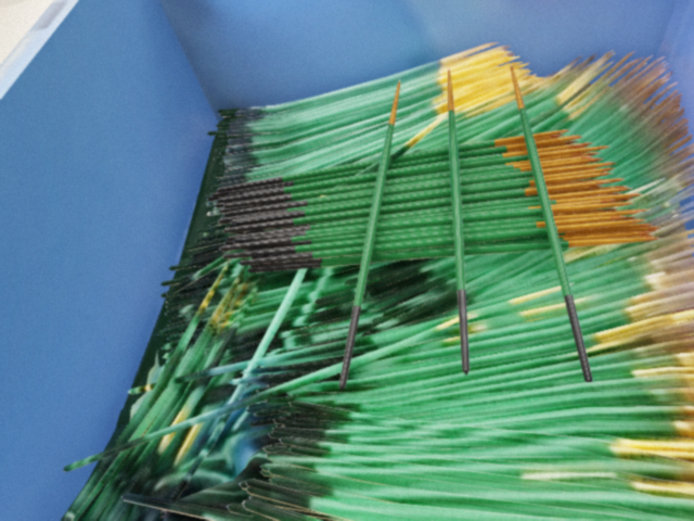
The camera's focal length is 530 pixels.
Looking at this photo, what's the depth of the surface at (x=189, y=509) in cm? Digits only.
16.6
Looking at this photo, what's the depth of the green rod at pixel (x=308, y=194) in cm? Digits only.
26.4
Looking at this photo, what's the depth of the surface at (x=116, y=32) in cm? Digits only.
25.6
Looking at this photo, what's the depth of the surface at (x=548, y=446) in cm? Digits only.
16.8
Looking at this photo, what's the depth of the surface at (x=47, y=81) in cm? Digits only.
21.1
